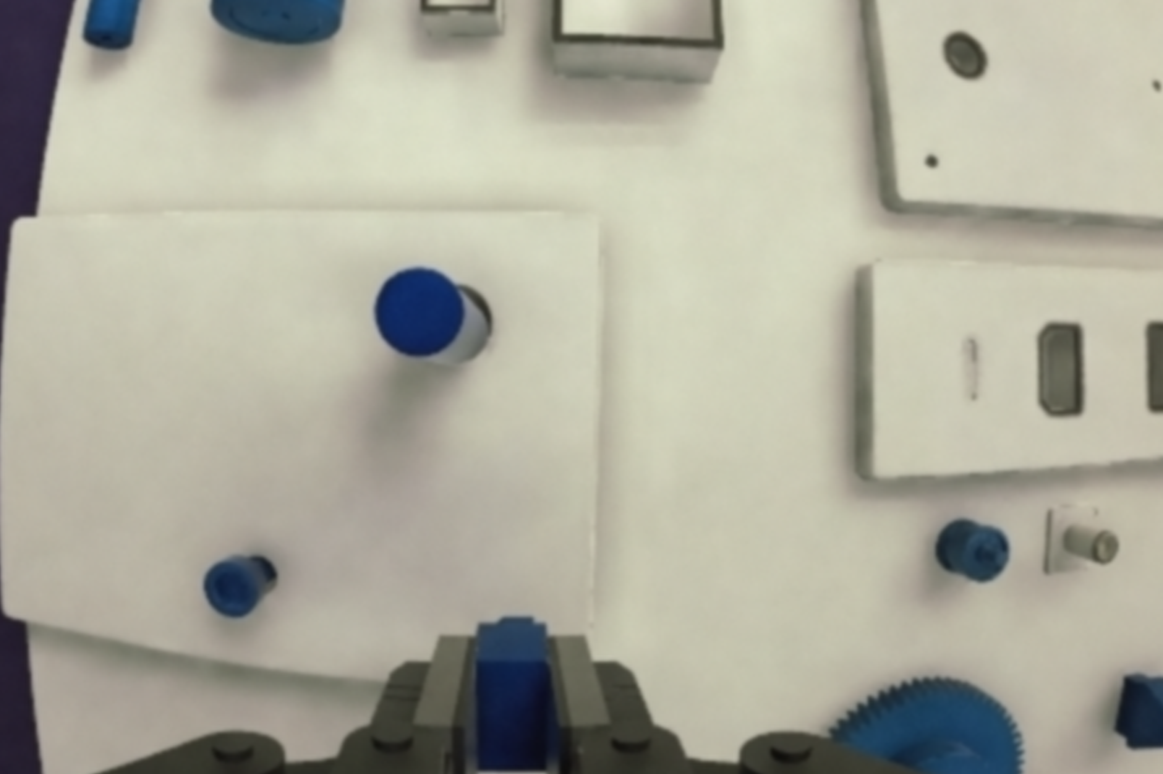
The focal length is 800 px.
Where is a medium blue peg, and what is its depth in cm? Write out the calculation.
Position in the image: (424, 304)
Edge pixels: (397, 352), (459, 290)
Size in pixels = √((459 - 397)² + (352 - 290)²) = 88 px
Real size ≈ 1.5 cm
Depth = focal length × real size / size in pixels = 800 × 1.5 / 88 = 13.6 cm
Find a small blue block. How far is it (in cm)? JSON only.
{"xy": [1151, 699], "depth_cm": 14.7}
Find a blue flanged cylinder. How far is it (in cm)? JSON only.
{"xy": [983, 555], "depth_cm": 15.6}
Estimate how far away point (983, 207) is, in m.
0.174
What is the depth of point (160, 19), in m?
0.201
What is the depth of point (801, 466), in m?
0.177
